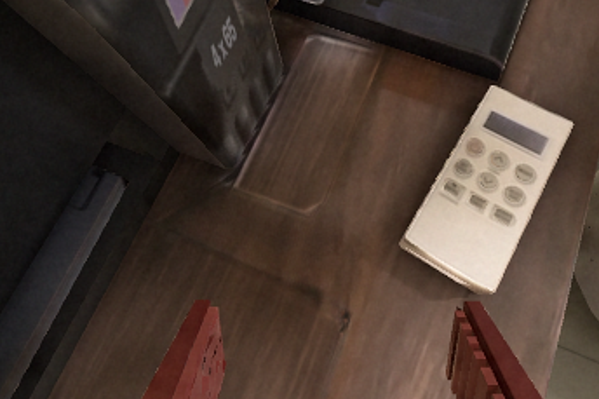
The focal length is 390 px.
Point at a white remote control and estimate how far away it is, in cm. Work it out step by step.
Location: (497, 159)
Endpoints: (444, 167), (532, 211)
Size in pixels = √((532 - 444)² + (211 - 167)²) = 98 px
Physical size ≈ 5.1 cm
Distance = focal length · physical size / size in pixels = 390 · 5.1 / 98 = 20.3 cm
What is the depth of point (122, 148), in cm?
24.2
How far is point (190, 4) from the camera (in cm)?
14.5
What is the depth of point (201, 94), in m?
0.17
